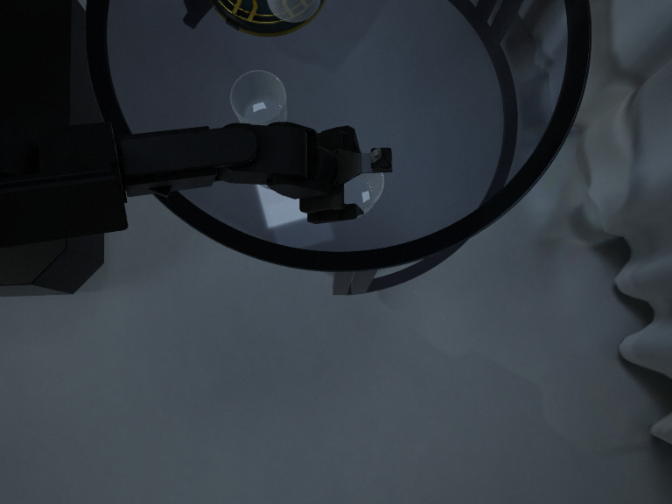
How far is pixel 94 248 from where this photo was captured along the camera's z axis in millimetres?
1387

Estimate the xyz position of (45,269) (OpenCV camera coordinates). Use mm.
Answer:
(-508, 30, 1231)

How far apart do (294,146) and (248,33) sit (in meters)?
0.363

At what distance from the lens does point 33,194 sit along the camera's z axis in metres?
0.707

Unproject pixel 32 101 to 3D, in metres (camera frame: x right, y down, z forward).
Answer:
(-0.548, -0.273, 1.272)

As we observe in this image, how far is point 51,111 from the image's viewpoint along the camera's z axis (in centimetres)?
127.0

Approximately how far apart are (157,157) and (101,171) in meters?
0.065

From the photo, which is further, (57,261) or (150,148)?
(57,261)

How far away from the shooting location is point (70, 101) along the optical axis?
1278 mm

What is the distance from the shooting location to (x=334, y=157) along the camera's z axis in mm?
896

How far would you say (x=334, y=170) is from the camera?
887 millimetres

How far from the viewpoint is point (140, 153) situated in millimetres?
761

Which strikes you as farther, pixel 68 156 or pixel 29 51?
pixel 29 51

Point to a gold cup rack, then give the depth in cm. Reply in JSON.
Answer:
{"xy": [273, 35], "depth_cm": 109.4}

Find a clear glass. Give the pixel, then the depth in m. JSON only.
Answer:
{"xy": [258, 107], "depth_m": 1.076}

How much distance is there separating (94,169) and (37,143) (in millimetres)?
105

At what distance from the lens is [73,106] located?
4.236 feet

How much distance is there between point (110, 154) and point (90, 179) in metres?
0.040

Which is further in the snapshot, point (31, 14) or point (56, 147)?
point (31, 14)
